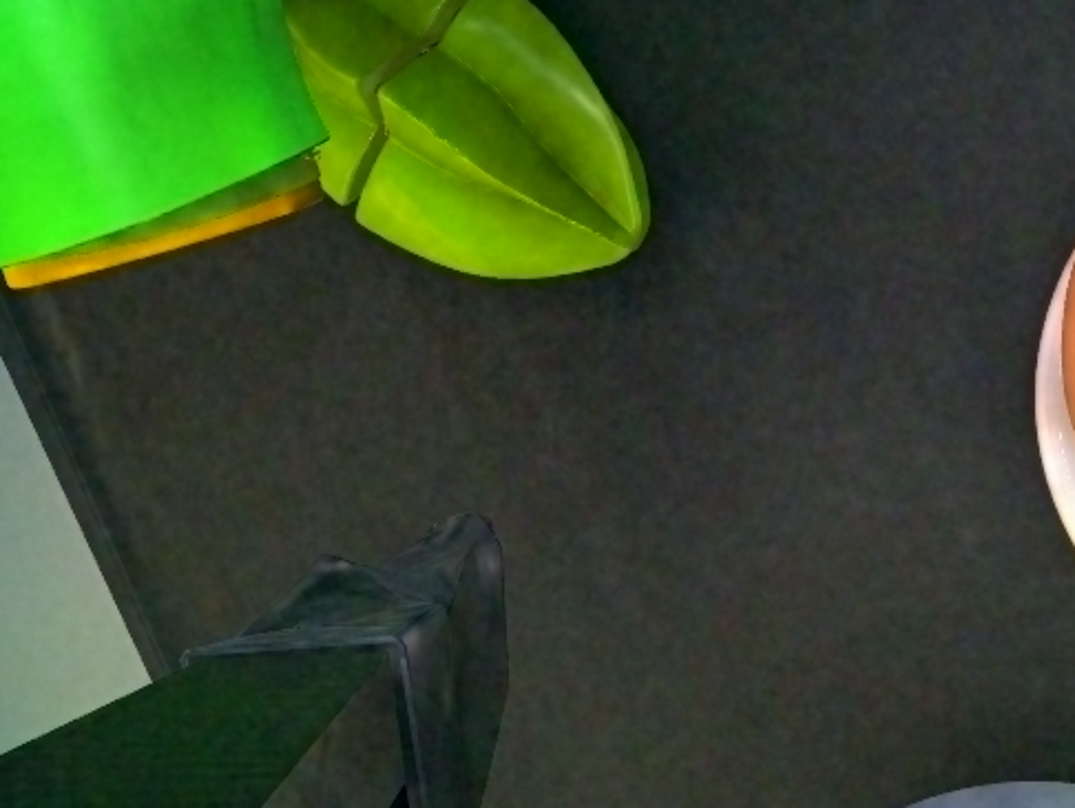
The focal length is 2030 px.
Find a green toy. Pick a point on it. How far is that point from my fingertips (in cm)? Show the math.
Where the fingertips would meet: pixel (876, 528), depth ≈ 15.0 cm
Green toy: pixel (458, 189), depth ≈ 36.1 cm
Forward = object depth - fingertip depth = 36.1 - 15.0 = 21.1 cm
Right of the fingertips ≈ -6.5 cm
Down from the fingertips ≈ -5.6 cm
Total distance = √(forward² + right² + down²) = √(21.1² + (-6.5)² + (-5.6)²) = 22.8 cm
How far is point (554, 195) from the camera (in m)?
0.35
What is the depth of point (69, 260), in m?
0.14
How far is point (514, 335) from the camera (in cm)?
39.8
